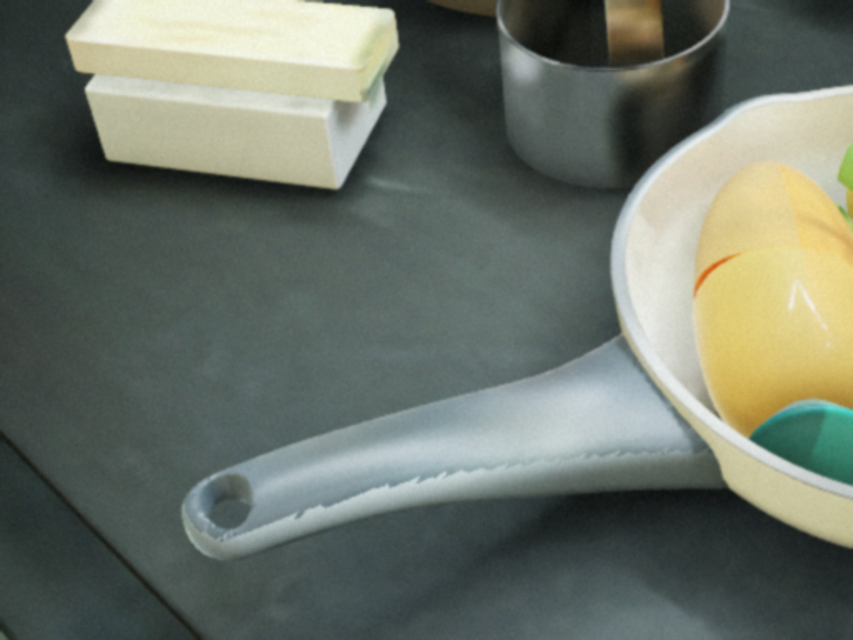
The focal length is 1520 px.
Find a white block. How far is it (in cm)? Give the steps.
Location: (129, 122)
Opposite edges: (98, 130), (369, 133)
Apparent size = sqrt((369 - 98)^2 + (133 - 130)^2) = 271 px
Physical size ≈ 6.8 cm
Distance = focal length * physical size / apparent size = 1520 * 6.8 / 271 = 38.1 cm
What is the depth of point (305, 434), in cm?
31.6
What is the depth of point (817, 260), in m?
0.282
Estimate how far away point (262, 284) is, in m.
0.351
